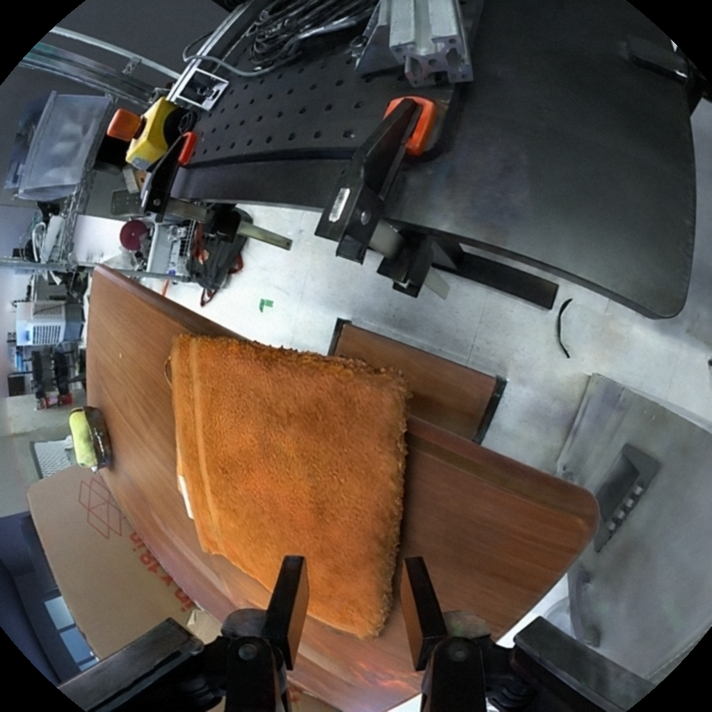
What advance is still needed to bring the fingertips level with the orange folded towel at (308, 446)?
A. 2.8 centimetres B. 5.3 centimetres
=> B
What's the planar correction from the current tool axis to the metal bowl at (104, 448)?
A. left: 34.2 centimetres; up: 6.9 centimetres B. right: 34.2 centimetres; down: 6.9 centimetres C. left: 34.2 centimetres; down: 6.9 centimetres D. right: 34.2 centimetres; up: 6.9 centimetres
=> C
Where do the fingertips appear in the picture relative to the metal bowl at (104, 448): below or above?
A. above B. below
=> B
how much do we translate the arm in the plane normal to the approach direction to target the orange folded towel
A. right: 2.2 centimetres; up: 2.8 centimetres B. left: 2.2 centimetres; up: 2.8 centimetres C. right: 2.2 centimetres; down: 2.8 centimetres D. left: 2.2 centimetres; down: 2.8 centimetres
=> B
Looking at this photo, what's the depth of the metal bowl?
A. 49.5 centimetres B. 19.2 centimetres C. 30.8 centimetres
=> C
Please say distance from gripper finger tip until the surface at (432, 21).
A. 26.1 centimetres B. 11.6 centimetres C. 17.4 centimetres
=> A
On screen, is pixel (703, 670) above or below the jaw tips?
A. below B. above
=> A
